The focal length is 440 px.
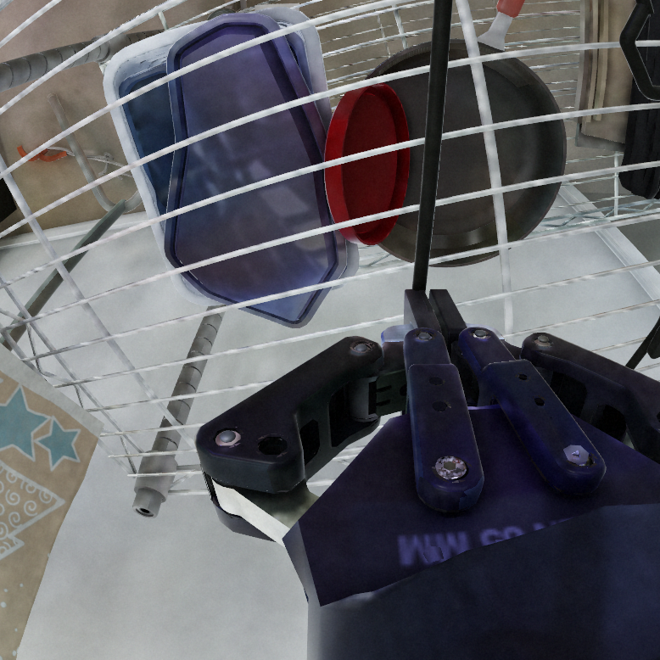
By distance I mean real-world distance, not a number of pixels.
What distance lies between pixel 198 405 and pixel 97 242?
462mm

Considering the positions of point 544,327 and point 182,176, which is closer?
point 544,327

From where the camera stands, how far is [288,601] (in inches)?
15.76

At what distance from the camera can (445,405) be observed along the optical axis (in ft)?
0.288

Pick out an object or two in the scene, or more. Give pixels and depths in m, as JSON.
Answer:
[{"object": "wire rack", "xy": [102, 47], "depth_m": 0.368}, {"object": "pole", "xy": [137, 198], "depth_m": 0.934}]

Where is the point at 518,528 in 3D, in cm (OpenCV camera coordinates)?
(3.3, 3.5, 6.6)

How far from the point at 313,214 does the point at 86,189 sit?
0.222 m

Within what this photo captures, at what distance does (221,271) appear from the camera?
16.63 inches

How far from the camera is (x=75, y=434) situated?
248mm

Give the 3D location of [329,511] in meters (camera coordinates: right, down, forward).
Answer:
(0.000, 0.032, 0.073)

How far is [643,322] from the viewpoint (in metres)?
0.642

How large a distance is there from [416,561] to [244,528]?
0.046m

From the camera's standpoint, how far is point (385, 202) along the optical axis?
0.444m

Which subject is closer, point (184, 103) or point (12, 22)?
point (184, 103)

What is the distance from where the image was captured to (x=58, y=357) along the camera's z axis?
0.312 m

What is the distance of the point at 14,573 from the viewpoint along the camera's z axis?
0.175 m

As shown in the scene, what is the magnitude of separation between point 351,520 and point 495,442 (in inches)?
1.41

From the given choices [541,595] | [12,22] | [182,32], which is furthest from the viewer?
[12,22]
